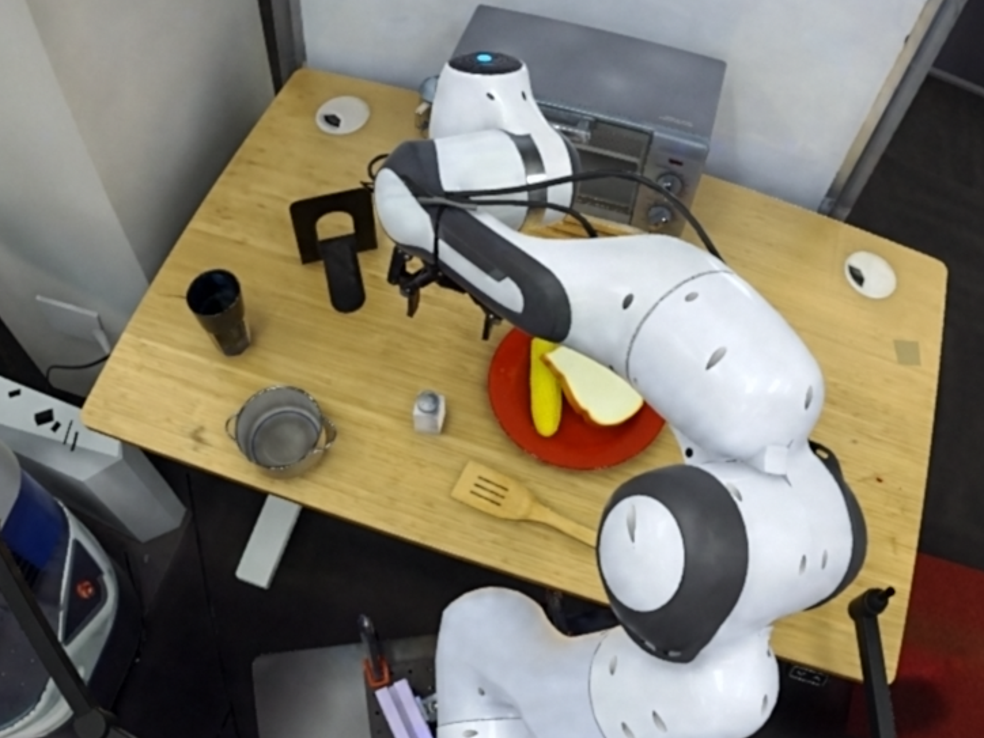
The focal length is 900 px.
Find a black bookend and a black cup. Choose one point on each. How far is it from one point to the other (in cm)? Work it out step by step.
Black bookend: pixel (339, 254), depth ≈ 130.1 cm
Black cup: pixel (229, 320), depth ≈ 112.0 cm
Gap across the image ≈ 16.2 cm
Depth gap = 130.1 − 112.0 = 18.1 cm
Total distance = √(gap across the image² + depth gap²) = √(16.2² + 18.1²) = 24.3 cm
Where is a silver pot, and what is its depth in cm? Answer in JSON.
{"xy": [268, 439], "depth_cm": 117.9}
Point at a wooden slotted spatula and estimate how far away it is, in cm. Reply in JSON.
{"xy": [525, 500], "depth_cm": 119.0}
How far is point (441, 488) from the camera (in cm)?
119.0
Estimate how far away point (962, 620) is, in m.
2.12
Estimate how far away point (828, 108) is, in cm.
132.8
